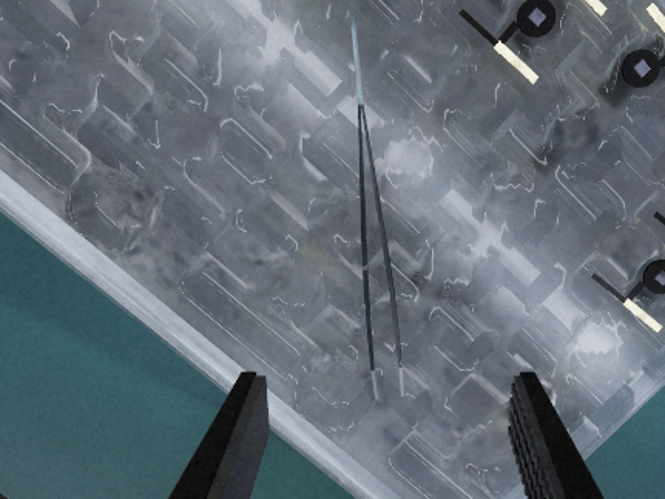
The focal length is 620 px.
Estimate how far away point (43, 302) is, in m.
0.237
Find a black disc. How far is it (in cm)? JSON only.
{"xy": [664, 275], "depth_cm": 24.1}
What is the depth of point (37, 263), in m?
0.234
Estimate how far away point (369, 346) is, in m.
0.237
